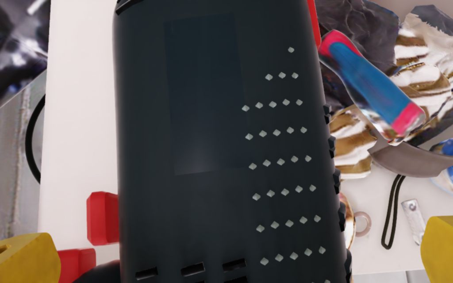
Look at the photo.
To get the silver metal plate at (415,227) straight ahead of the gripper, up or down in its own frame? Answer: Shift down.
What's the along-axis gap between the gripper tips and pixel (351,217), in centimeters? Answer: Roughly 20.1 cm.
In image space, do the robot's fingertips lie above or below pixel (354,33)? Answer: The robot's fingertips appear below pixel (354,33) in the image.
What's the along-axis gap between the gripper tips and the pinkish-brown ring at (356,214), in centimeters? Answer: Roughly 21.7 cm.
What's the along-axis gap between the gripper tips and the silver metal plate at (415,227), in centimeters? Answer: Roughly 21.3 cm.
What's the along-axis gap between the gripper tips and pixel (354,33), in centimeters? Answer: Roughly 33.3 cm.
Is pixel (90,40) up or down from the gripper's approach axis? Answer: In the gripper's frame, the vertical direction toward pixel (90,40) is up.
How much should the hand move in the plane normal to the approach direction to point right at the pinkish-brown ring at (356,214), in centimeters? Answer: It's 13.1 cm to the right and 18.7 cm down.
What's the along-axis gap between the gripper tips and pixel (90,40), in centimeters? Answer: Roughly 10.1 cm.
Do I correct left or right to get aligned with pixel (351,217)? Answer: Pixel (351,217)? right.
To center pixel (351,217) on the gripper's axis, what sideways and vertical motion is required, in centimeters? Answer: The sideways and vertical offset from the gripper's axis to pixel (351,217) is 11.9 cm to the right and 17.6 cm down.
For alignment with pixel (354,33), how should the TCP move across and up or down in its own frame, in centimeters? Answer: To line the gripper up with pixel (354,33) in its own frame, it should move 13.7 cm to the right and 3.5 cm down.
